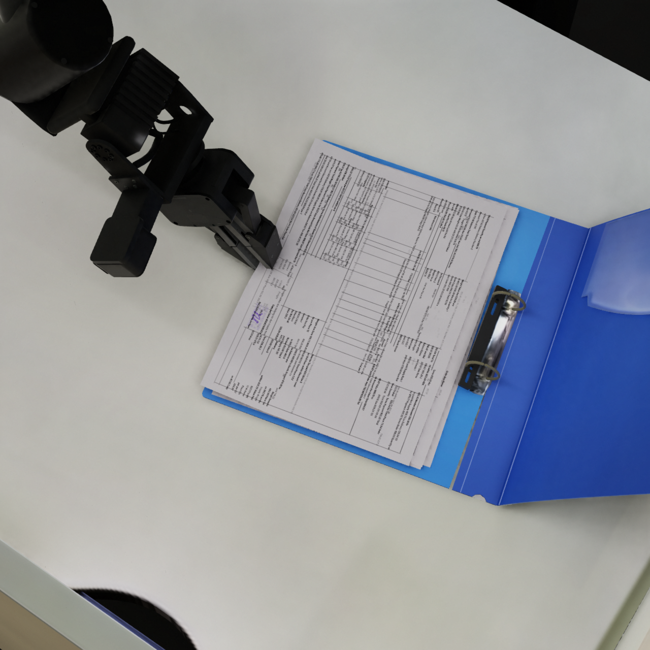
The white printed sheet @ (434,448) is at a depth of 1.3 m.
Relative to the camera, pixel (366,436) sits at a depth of 1.3 m.
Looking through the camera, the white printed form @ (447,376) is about 1.3 m away.
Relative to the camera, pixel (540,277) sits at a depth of 1.4 m.
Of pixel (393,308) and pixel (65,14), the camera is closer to pixel (65,14).
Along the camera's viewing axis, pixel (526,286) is 1.4 m out.
